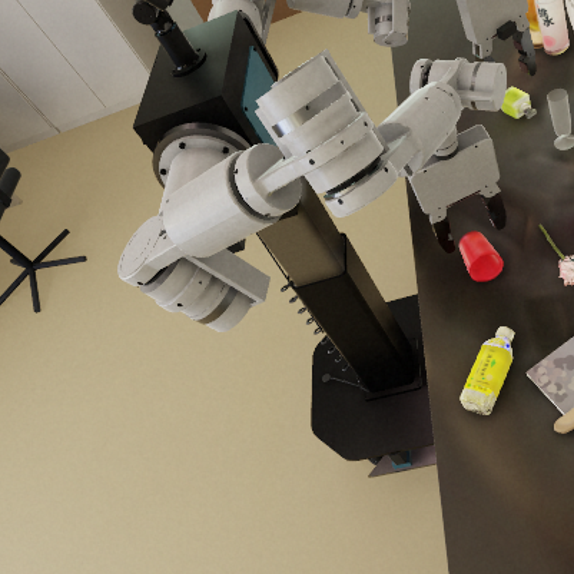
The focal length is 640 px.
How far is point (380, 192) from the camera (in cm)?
67.8
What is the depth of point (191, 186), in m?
0.776
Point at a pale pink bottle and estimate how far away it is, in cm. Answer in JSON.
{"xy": [553, 12], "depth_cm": 166.2}
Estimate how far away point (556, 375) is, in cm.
118.1
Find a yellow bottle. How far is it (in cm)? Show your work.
Location: (488, 368)
Edges: (472, 412), (504, 336)
Apparent size = √((504 − 472)² + (412 − 336)²) = 82 px
Physical size ≈ 15.6 cm
Depth = focal length × physical size ÷ apparent size = 640 × 15.6 ÷ 82 = 121.8 cm
